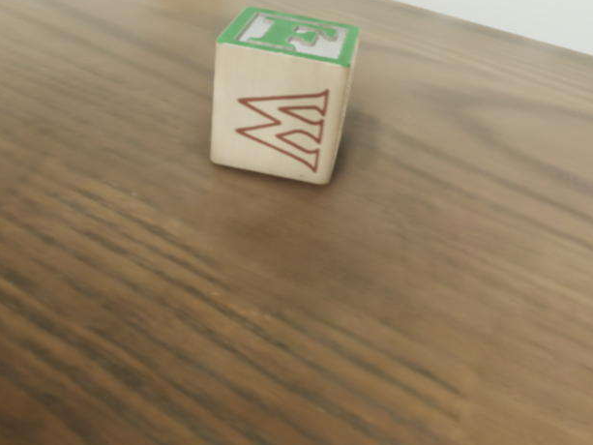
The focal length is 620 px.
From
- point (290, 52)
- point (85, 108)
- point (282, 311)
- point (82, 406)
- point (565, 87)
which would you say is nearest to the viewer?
point (82, 406)

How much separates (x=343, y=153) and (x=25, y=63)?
0.10 metres

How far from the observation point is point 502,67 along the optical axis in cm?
24.0

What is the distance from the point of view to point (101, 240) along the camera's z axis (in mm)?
121

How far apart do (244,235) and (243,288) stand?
0.055 feet

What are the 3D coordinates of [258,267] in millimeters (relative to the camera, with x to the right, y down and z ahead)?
(-7, 9, 120)

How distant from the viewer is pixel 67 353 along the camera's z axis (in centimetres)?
9.6

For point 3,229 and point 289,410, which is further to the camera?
point 3,229

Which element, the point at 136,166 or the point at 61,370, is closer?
the point at 61,370

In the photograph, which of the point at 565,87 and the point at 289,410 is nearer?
the point at 289,410

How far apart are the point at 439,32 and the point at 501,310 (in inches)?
7.10

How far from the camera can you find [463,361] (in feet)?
0.35

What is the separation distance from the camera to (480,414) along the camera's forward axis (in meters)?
0.10

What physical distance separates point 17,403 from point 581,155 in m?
0.16

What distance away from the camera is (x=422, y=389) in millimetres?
99

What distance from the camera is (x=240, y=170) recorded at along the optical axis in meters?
0.15

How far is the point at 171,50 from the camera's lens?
0.682ft

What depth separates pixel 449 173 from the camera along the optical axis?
6.37 inches

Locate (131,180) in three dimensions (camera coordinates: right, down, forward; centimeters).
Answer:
(-3.7, -0.9, 13.9)

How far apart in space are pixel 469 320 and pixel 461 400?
20mm

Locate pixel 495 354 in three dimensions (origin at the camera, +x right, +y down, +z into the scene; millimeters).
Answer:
(35, 23, 108)

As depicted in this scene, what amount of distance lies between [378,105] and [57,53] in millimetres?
101

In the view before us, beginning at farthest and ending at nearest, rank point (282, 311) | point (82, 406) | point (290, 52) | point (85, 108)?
point (85, 108) → point (290, 52) → point (282, 311) → point (82, 406)
